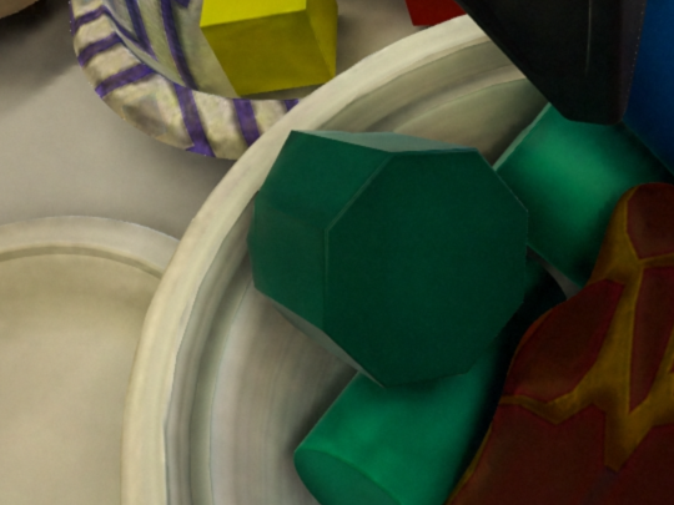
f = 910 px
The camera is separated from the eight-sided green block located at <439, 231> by 14.7 cm.
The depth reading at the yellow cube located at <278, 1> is 23.0 cm.
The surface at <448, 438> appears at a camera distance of 16.3 cm.
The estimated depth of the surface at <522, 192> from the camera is 16.2 cm.
